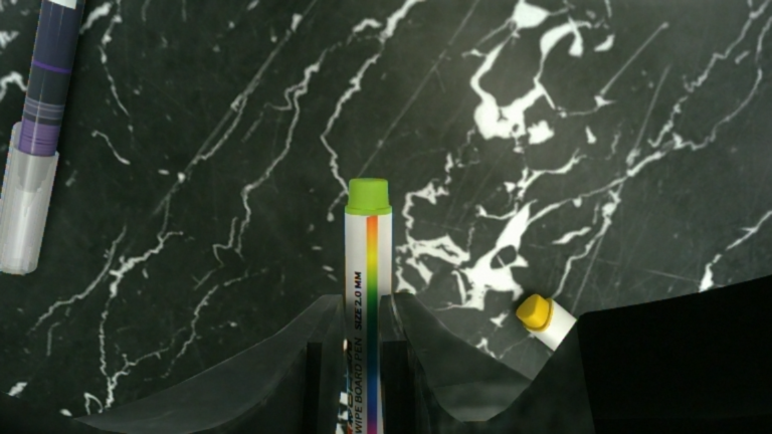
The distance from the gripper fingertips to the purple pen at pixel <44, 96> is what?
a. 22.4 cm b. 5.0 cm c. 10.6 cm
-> c
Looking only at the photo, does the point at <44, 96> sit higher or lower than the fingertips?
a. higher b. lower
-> a
